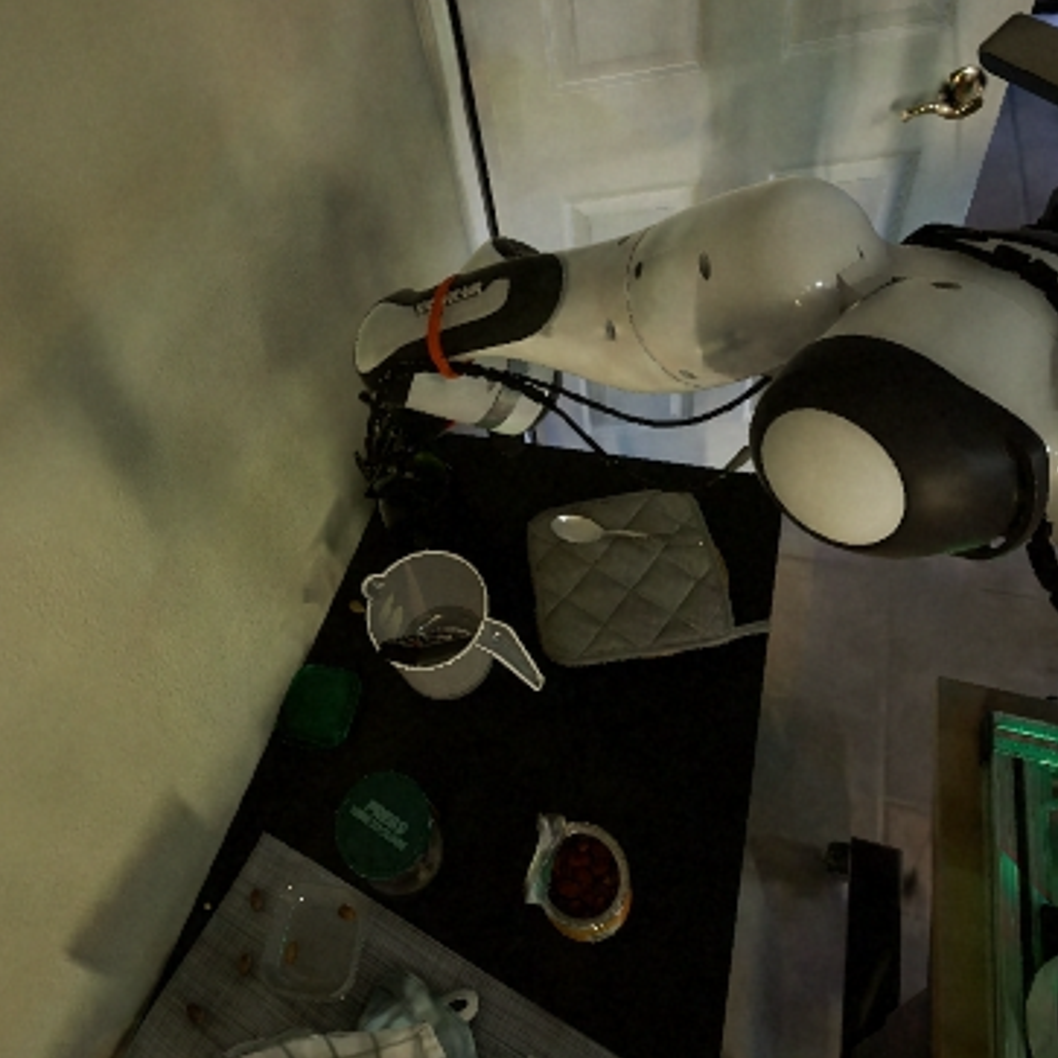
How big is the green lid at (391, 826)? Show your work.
True span ~ 8.7 cm
Edge pixels: (335, 826), (431, 826)
Span in pixels = 431 - 335 = 96 px
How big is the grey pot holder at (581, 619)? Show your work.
True span ~ 21.0 cm
Edge pixels: (533, 592), (716, 561)
Span in pixels = sqrt((716 - 533)**2 + (592 - 561)**2) = 186 px
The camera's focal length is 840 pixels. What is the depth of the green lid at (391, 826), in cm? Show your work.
Depth = focal length * true span / span in pixels = 840 * 8.7 / 96 = 76.1 cm
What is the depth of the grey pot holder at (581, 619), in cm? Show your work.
Depth = focal length * true span / span in pixels = 840 * 21.0 / 186 = 94.8 cm
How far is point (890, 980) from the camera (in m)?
1.179
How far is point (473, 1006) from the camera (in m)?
0.729
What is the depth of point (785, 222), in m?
0.419
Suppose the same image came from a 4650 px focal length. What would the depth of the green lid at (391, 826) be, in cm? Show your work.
Depth = focal length * true span / span in pixels = 4650 * 8.7 / 96 = 421.4 cm
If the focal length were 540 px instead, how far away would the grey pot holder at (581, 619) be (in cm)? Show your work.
Depth = focal length * true span / span in pixels = 540 * 21.0 / 186 = 61.0 cm
